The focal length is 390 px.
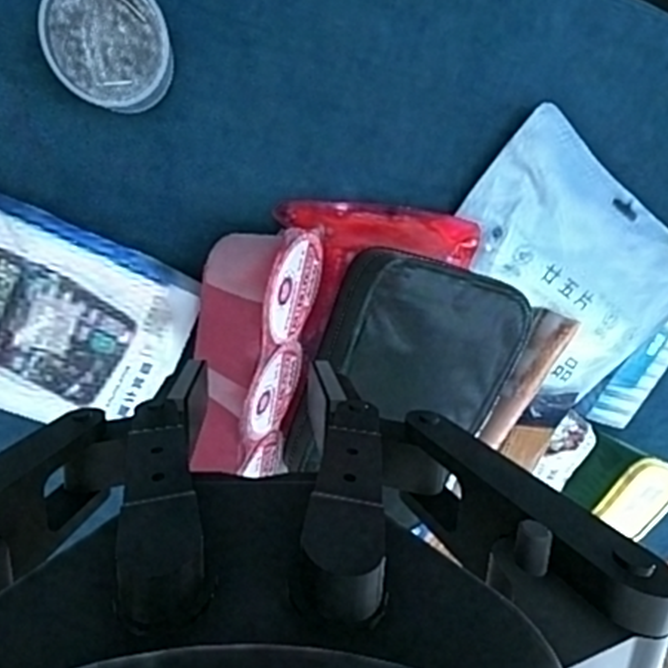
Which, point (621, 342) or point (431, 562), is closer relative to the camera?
point (431, 562)

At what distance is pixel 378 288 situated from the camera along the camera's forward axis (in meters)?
0.25

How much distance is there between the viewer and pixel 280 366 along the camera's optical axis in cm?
25.3

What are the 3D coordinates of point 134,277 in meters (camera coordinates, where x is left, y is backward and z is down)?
(0.126, -0.221, -0.037)

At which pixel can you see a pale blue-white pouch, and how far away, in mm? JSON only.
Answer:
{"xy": [533, 193], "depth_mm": 301}

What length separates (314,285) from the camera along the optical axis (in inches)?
10.44

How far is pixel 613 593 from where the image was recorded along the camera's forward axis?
7.3 centimetres

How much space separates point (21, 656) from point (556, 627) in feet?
0.25

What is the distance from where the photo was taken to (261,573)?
64 millimetres

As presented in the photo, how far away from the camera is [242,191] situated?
0.25 m

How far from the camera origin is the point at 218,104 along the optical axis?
0.22 meters

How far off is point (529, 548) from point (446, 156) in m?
0.27

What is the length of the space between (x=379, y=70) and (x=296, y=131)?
64 mm

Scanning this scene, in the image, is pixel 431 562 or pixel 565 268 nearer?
pixel 431 562

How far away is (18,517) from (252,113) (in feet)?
0.78

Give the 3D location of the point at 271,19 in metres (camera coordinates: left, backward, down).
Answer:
(0.040, -0.212, -0.188)

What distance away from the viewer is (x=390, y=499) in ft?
1.05

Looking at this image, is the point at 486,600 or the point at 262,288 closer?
the point at 486,600
